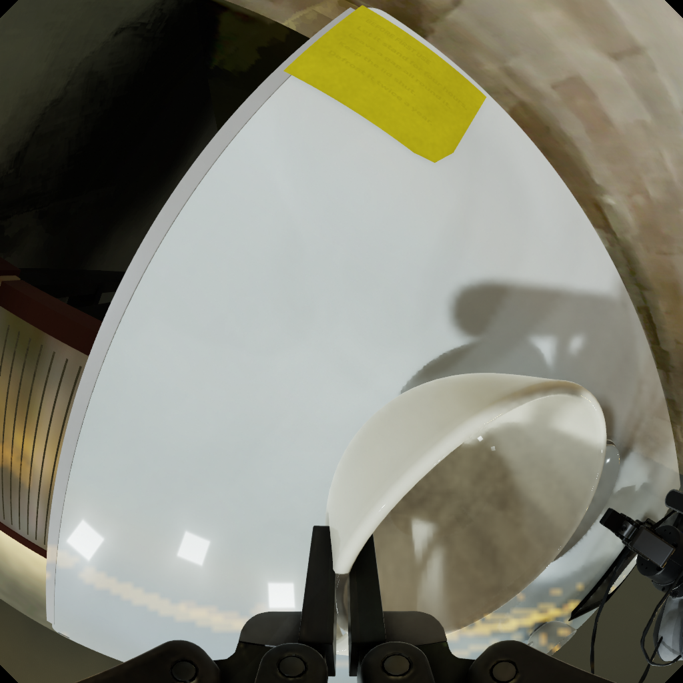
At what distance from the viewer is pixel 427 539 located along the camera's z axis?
0.409 ft

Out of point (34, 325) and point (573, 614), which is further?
point (573, 614)

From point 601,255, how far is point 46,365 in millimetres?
456

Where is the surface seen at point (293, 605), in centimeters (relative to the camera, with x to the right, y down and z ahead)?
(-3.7, 20.2, 18.8)

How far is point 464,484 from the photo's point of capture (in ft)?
0.441

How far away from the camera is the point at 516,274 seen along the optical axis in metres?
0.183

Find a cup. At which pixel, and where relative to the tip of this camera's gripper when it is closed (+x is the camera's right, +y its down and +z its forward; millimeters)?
(550, 641), offset (380, 486, 236)

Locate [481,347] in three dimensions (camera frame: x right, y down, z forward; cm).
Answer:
(8.5, 0.4, 18.4)

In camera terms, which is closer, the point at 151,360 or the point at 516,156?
the point at 151,360

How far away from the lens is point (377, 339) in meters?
0.165

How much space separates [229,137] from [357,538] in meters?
0.164

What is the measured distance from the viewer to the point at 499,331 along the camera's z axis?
186 mm

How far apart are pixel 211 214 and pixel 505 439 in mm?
166

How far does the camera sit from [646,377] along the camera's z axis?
272 millimetres

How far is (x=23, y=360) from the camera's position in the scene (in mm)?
166

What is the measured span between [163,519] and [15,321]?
0.622ft

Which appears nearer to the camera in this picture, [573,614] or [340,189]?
[340,189]

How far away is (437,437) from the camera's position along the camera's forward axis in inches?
2.45
